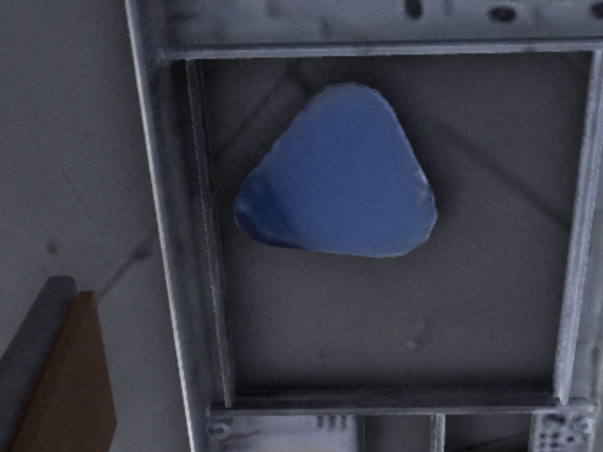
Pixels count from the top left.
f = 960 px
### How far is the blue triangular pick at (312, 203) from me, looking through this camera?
0.146 m.

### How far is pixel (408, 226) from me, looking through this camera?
0.147 m.

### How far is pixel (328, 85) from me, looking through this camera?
0.139 m.

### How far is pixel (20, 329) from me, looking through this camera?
0.123 m.

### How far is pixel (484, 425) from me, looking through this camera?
0.172 m.

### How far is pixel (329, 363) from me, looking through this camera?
0.166 m.

